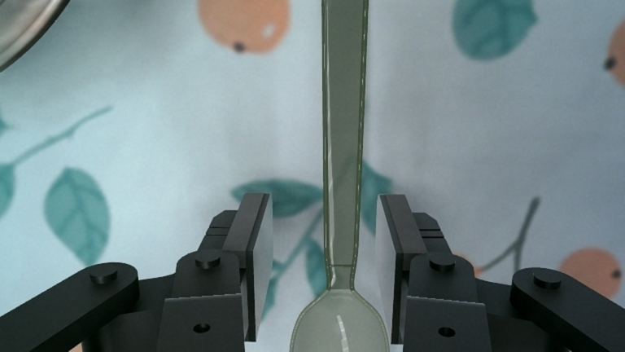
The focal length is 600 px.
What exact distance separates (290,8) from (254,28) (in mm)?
11

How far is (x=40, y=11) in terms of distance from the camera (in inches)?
4.73

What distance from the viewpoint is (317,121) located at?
6.60 inches

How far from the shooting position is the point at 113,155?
172 millimetres

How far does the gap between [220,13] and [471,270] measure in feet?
0.303

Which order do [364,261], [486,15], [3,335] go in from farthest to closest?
[364,261]
[486,15]
[3,335]

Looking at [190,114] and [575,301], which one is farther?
[190,114]

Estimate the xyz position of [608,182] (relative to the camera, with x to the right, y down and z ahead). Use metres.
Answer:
(0.085, 0.002, 0.172)

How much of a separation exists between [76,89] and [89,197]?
1.28 inches

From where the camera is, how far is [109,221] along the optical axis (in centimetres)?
18.0

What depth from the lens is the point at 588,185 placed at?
0.173m

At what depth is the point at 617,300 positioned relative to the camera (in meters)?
0.186

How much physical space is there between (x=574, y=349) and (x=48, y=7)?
11.6cm

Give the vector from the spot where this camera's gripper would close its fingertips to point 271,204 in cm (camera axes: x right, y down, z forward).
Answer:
(-1.4, -0.8, 0.2)

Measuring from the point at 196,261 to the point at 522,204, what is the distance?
0.103 metres

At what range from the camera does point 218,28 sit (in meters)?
0.159

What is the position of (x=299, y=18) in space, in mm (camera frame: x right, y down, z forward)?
(-4, -41, 158)

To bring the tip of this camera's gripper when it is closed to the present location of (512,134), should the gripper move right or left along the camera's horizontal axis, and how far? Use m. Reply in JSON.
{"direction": "right", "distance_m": 0.053}

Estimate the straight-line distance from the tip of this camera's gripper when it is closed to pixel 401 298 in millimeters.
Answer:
35

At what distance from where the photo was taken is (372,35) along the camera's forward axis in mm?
159

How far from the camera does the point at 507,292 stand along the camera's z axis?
4.57 inches

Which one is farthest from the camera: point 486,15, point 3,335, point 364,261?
point 364,261

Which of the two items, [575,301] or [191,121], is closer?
[575,301]

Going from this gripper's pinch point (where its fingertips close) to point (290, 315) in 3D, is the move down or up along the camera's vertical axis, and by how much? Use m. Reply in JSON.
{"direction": "down", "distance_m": 0.028}

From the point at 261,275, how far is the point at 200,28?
6.8 cm

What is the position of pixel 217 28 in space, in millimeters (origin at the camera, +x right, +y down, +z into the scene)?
(-25, -39, 159)
